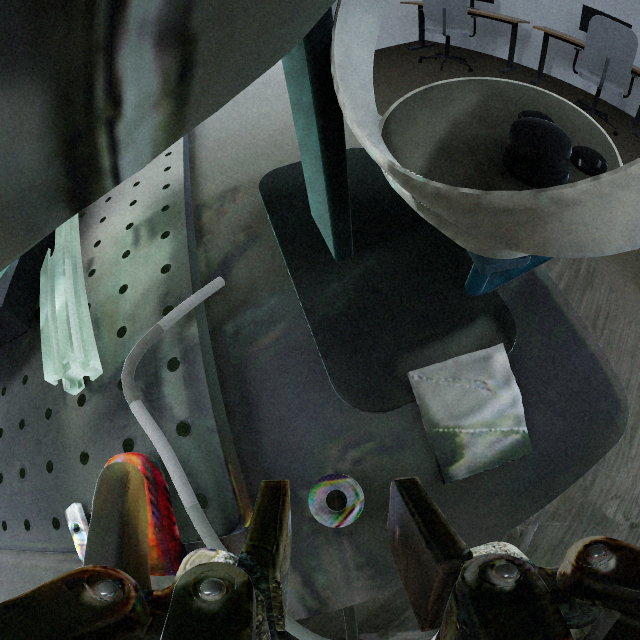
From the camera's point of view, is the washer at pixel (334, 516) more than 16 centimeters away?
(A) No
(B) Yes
A
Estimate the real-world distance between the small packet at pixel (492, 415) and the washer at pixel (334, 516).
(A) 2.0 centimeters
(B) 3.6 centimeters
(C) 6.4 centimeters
C
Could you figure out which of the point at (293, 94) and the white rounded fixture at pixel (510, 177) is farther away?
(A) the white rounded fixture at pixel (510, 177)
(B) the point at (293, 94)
B
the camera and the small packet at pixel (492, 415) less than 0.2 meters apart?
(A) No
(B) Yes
B
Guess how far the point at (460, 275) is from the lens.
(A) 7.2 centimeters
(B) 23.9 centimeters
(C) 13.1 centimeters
C
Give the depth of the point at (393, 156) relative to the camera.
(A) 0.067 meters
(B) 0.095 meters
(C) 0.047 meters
A
